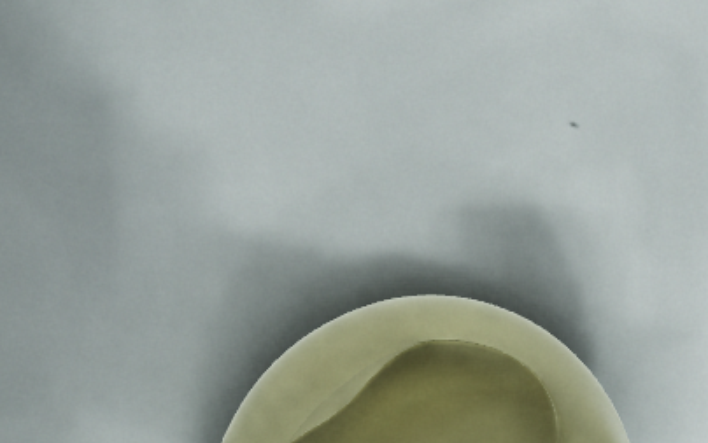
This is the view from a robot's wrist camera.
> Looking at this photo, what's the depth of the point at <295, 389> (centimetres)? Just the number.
13.3
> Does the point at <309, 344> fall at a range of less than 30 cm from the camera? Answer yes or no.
Yes.
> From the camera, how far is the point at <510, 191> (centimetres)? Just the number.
15.7
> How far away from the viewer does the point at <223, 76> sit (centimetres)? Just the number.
16.0
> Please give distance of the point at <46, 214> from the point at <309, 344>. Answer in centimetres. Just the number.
5.2
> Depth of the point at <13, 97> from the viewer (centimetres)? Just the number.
16.1
